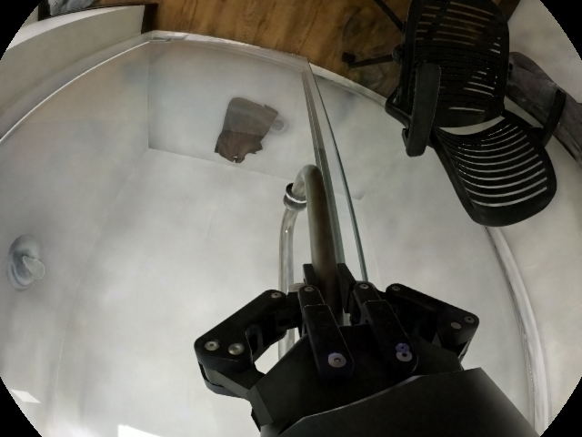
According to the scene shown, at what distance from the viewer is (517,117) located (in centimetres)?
45.8

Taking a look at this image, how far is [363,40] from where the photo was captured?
796mm

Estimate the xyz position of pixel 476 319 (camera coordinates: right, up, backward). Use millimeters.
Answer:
(90, -49, -77)

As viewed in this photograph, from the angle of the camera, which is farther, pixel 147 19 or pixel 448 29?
pixel 147 19

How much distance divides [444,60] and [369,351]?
2.824 feet

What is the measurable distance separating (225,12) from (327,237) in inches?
43.22

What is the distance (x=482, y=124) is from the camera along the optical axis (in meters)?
0.712

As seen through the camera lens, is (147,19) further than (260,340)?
Yes

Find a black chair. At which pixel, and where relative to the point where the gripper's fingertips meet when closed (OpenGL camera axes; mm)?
(417, 106), offset (238, 274, -215)

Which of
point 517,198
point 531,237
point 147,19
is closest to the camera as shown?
point 517,198

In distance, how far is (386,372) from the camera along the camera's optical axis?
62 mm

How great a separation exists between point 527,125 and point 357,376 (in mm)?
931

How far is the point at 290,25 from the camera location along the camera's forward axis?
2.474 feet

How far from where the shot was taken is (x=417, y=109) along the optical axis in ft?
1.274

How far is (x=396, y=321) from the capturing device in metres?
0.082

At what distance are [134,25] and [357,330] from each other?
3.801 ft

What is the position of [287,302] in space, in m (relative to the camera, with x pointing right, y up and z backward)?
(-0.002, -0.045, -0.117)

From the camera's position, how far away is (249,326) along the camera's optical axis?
0.091 meters
